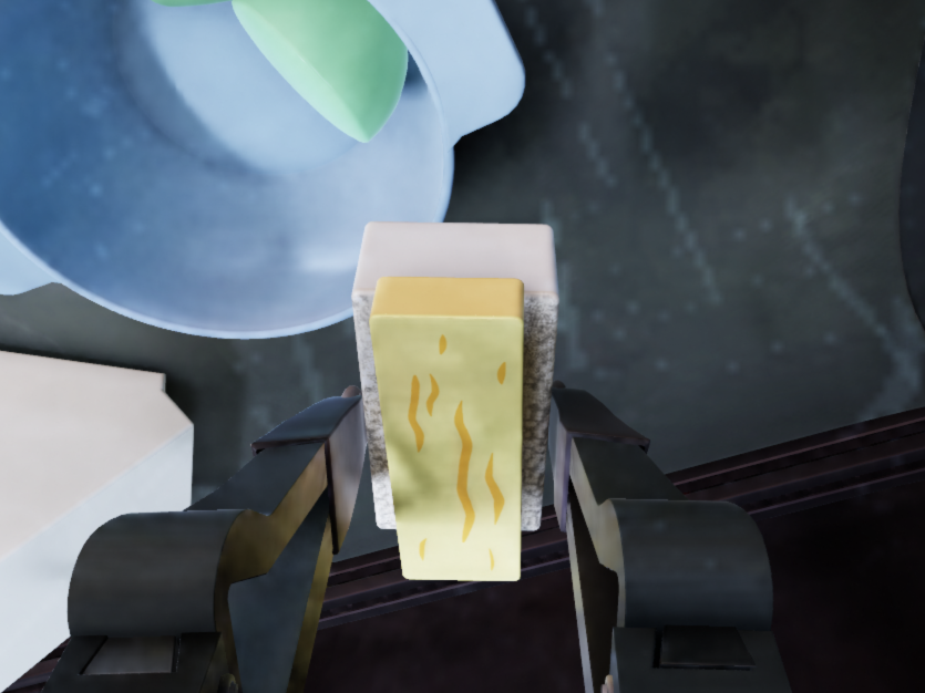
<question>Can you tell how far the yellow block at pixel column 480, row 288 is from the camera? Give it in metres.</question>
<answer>approx. 0.143 m</answer>
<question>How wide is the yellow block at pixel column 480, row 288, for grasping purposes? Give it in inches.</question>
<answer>approx. 1.4 in</answer>
